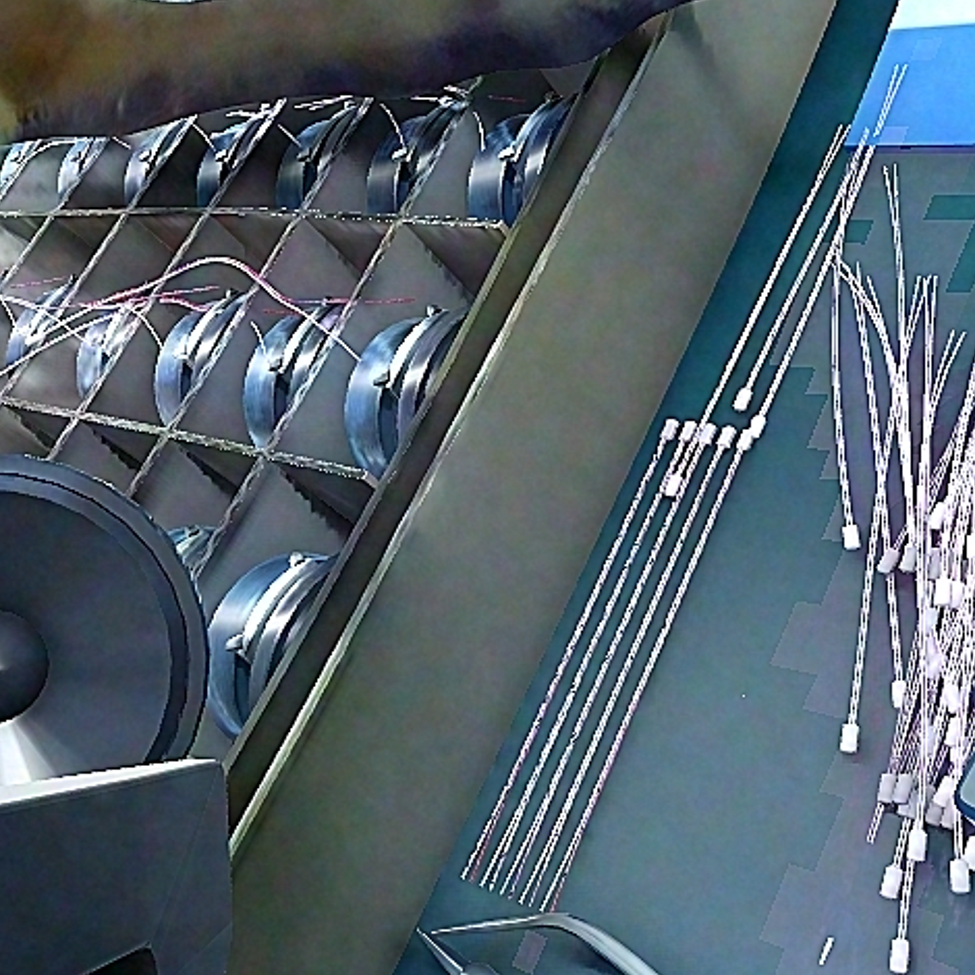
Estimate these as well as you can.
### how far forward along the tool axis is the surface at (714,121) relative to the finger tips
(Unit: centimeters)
Something like 29.4 centimeters.

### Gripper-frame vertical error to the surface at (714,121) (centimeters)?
Jog 5.5 centimeters up.

